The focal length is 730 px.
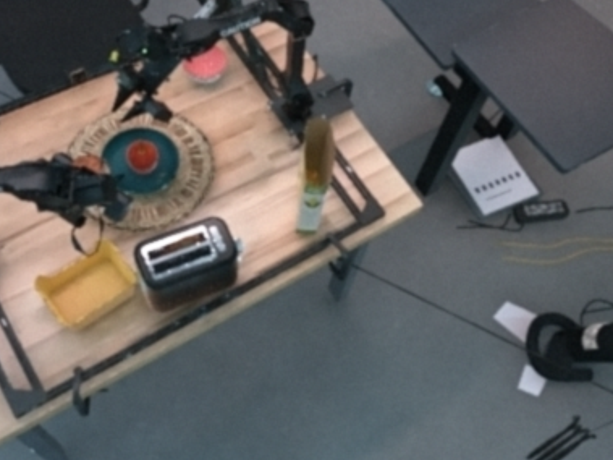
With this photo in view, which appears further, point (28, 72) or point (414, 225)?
point (414, 225)

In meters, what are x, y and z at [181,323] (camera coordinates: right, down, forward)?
(-0.288, 0.216, 1.717)

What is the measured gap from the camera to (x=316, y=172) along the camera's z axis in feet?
6.22

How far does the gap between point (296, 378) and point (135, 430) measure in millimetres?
551

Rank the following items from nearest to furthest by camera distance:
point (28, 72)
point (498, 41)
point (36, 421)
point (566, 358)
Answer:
point (36, 421), point (498, 41), point (28, 72), point (566, 358)

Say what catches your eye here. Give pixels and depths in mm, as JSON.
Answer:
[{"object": "black toaster", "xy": [220, 269], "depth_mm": 1656}, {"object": "cereal box", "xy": [322, 156], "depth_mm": 1839}, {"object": "yellow basket", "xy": [67, 300], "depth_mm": 1730}]

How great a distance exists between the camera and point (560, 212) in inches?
113.38

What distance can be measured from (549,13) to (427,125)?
82.8cm

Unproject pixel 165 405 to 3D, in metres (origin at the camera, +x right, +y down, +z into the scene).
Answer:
(-0.461, 0.578, 2.438)

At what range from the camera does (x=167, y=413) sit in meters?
2.43

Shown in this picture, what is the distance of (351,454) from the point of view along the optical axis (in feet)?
7.96

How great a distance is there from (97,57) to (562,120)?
4.910ft

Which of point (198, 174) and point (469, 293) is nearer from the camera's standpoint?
point (198, 174)

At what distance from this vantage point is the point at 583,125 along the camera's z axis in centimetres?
212.5

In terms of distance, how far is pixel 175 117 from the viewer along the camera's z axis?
198.1 centimetres

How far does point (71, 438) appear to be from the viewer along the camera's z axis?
7.761ft

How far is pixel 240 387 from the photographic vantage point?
2.49 m

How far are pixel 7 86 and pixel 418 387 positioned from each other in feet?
6.40
